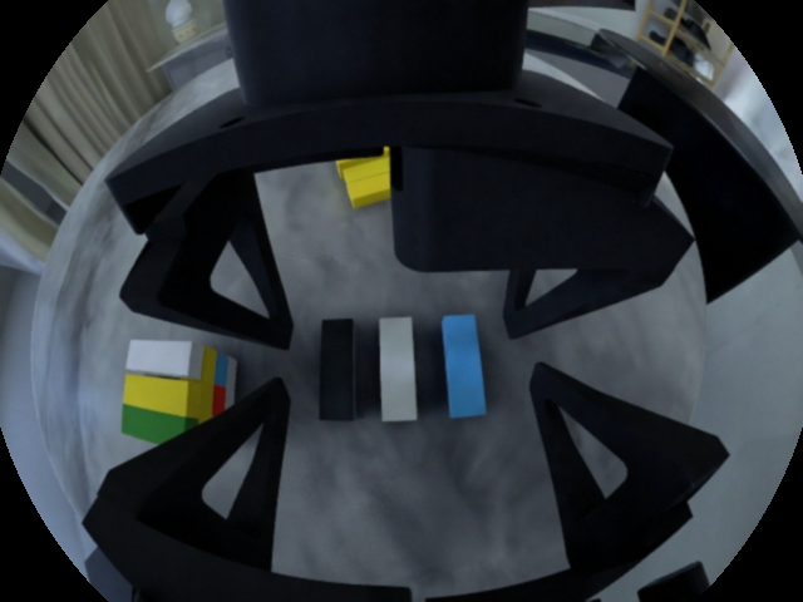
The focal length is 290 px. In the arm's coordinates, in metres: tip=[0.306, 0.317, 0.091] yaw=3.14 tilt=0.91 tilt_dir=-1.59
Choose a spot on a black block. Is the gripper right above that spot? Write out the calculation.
Black block: pixel (338, 344)
Spot straight below the gripper: (408, 392)
Error right in the picture: about -0.033 m
Error up in the picture: about 0.025 m
Picture right, in the arm's axes = (cos(yaw), sin(yaw)) = (cos(3.14), sin(3.14)) = (-1.000, 0.002)
Picture up, in the arm's axes = (-sin(yaw), cos(yaw)) = (-0.002, -1.000)
Move = error right * picture right + error up * picture up = -0.033 * (-1.000, 0.002) + 0.025 * (-0.002, -1.000) = (0.033, -0.025) m
New position = tip + move = (0.306, 0.317) + (0.033, -0.025) = (0.339, 0.292) m
Distance to move = sqrt(0.033^2 + (-0.025)^2) = 0.041 m
Lined up (within 0.02 m)? 0.041 >= 0.02, so no
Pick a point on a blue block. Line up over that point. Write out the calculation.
Blue block: pixel (463, 331)
Spot straight below the gripper: (408, 392)
Error right in the picture: about 0.029 m
Error up in the picture: about 0.028 m
Picture right, in the arm's axes = (cos(yaw), sin(yaw)) = (cos(3.14), sin(3.14)) = (-1.000, 0.002)
Picture up, in the arm's axes = (-sin(yaw), cos(yaw)) = (-0.002, -1.000)
Move = error right * picture right + error up * picture up = 0.029 * (-1.000, 0.002) + 0.028 * (-0.002, -1.000) = (-0.029, -0.028) m
New position = tip + move = (0.306, 0.317) + (-0.029, -0.028) = (0.277, 0.289) m
Distance to move = sqrt((-0.029)^2 + (-0.028)^2) = 0.040 m
Already lined up (within 0.02 m)? 0.040 >= 0.02, so no
